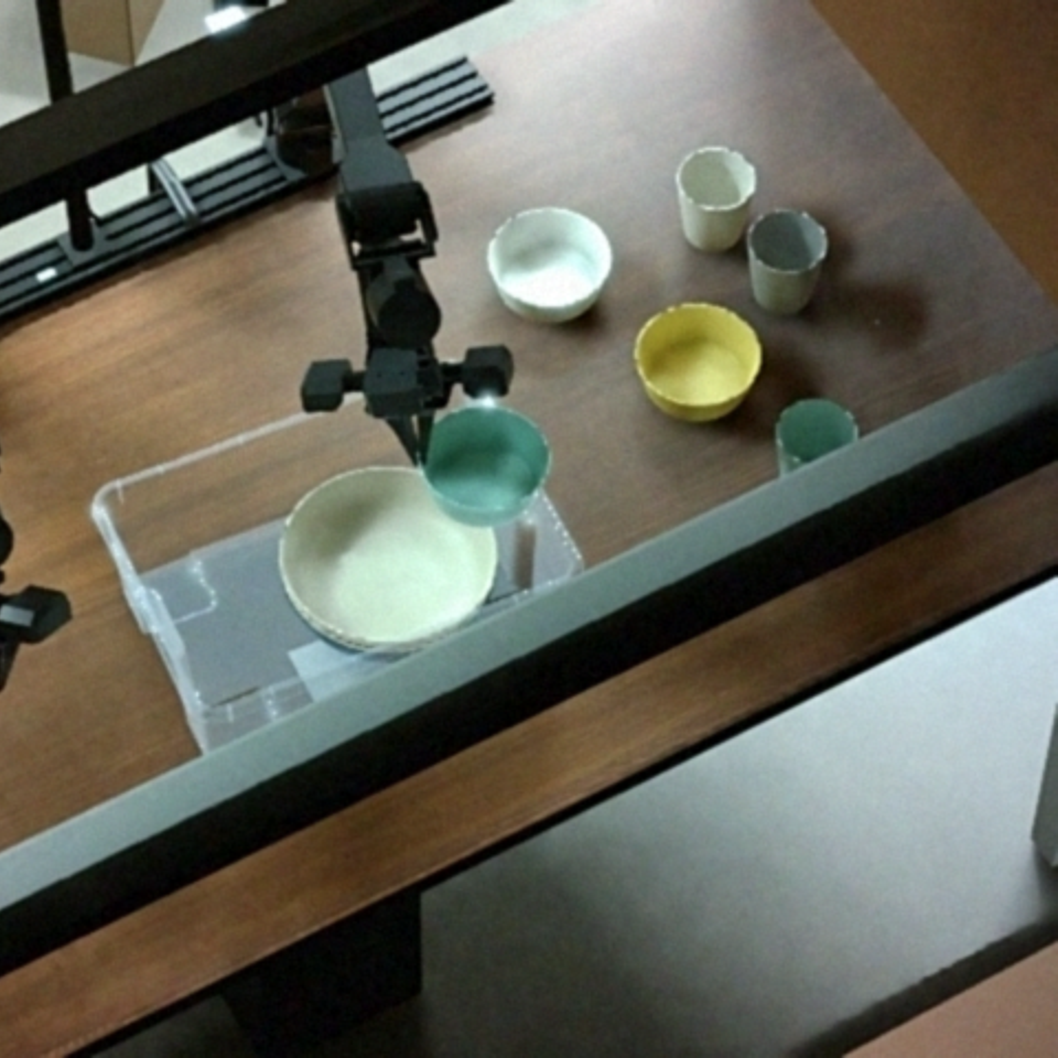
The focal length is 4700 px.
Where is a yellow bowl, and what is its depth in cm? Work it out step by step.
Pixel: (699, 364)
Edge pixels: (641, 333), (749, 387)
Size in the image = √((749 - 641)² + (387 - 333)²) = 121 px
Actual size ≈ 12.1 cm
Distance from the camera = focal length · actual size / size in the image = 4700 · 12.1 / 121 = 470.0 cm
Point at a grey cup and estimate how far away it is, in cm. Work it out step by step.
Pixel: (794, 267)
Edge pixels: (786, 209), (786, 312)
Size in the image = 312 - 209 = 103 px
Actual size ≈ 10.0 cm
Distance from the camera = focal length · actual size / size in the image = 4700 · 10.0 / 103 = 456.3 cm
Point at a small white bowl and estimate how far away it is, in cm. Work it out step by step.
Pixel: (552, 283)
Edge pixels: (489, 265), (610, 265)
Size in the image = 610 - 489 = 121 px
Actual size ≈ 11.8 cm
Distance from the camera = focal length · actual size / size in the image = 4700 · 11.8 / 121 = 458.3 cm
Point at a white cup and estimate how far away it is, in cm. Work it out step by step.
Pixel: (717, 221)
Edge pixels: (716, 148), (716, 250)
Size in the image = 250 - 148 = 102 px
Actual size ≈ 10.1 cm
Distance from the camera = focal length · actual size / size in the image = 4700 · 10.1 / 102 = 465.4 cm
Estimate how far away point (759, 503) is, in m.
3.992
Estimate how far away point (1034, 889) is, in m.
5.068
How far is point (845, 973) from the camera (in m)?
5.015
